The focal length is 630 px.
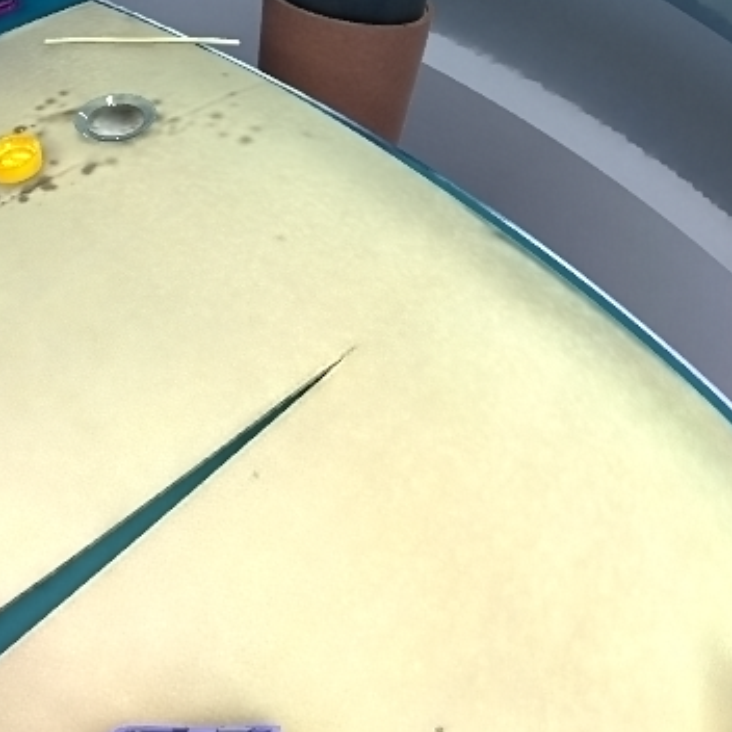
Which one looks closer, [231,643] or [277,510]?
[231,643]

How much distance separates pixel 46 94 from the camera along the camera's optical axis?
0.36m

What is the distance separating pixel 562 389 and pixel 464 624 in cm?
13.0

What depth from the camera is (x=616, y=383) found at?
1.056 ft

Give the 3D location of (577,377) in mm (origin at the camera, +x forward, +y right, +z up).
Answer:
(317, 110, -5)

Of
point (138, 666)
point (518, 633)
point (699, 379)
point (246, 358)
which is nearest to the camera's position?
point (138, 666)

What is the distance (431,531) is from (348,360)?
0.283 feet

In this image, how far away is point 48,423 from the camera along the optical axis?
238 mm

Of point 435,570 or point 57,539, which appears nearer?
point 57,539

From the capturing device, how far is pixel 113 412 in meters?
0.25

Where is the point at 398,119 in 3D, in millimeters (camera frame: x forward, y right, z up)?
(659, 44, 266)

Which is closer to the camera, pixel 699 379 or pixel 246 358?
pixel 246 358

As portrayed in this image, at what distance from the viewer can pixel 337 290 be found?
31.3 centimetres

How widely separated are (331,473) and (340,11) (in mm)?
461

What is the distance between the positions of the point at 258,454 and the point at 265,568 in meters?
0.05

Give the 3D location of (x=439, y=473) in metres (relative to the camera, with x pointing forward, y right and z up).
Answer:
(0.268, 0.032, -0.045)

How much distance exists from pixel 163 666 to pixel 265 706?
0.04 m

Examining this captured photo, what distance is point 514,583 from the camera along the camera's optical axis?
24.8 cm

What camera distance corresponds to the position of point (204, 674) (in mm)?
200

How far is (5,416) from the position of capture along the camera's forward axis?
9.24 inches

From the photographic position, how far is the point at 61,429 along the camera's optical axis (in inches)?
9.38

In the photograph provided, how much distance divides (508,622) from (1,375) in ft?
0.79

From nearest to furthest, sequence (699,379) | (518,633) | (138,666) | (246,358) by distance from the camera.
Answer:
(138,666) < (518,633) < (246,358) < (699,379)
